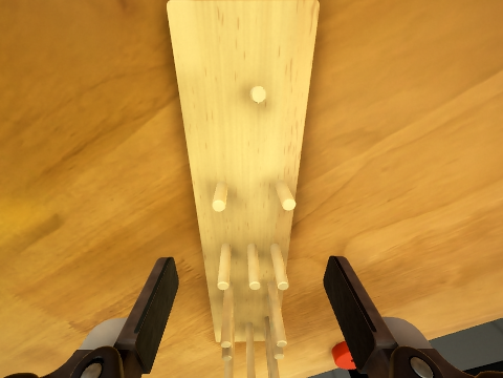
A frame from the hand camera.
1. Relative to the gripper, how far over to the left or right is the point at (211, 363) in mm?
38 millimetres left.
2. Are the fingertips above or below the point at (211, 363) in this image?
Above.
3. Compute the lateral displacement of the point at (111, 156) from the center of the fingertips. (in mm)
71 millimetres left.
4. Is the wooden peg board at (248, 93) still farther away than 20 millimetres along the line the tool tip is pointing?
No.
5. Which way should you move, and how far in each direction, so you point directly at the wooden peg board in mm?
2 millimetres left, 80 millimetres up.
